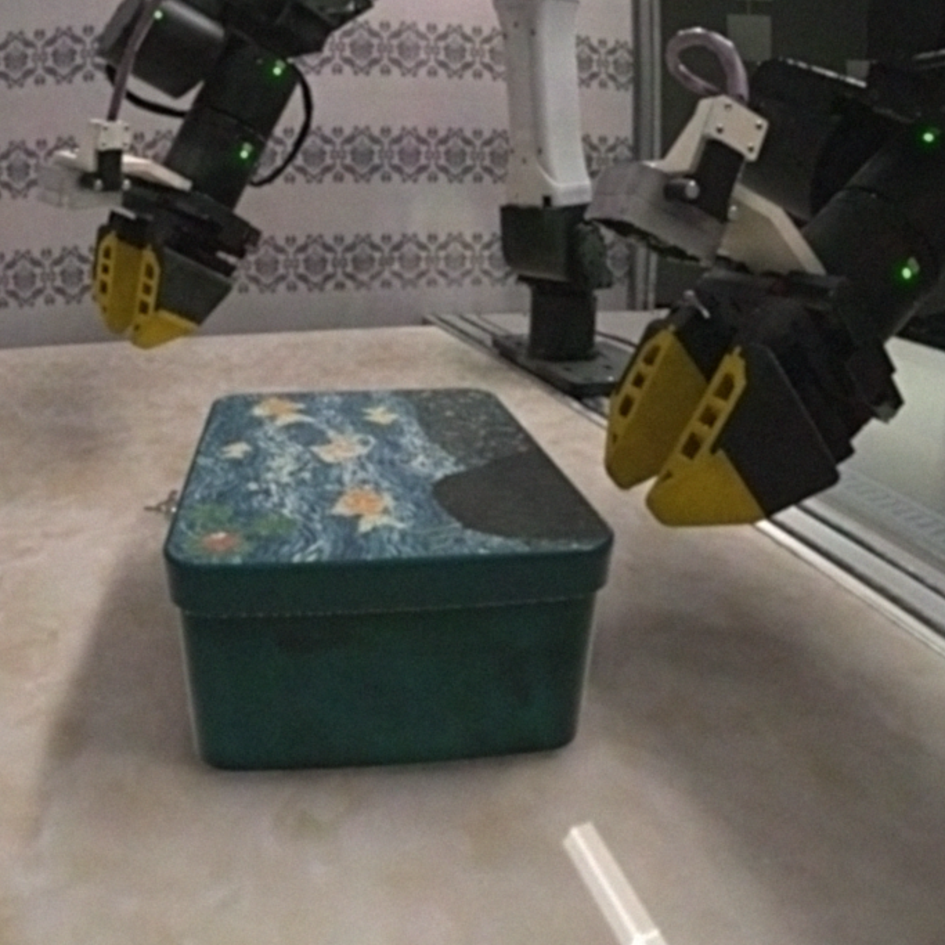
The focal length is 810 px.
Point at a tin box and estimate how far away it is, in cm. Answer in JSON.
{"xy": [414, 581], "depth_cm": 21.1}
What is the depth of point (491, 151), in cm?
98.7
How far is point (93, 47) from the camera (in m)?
0.859
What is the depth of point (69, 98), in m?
0.870
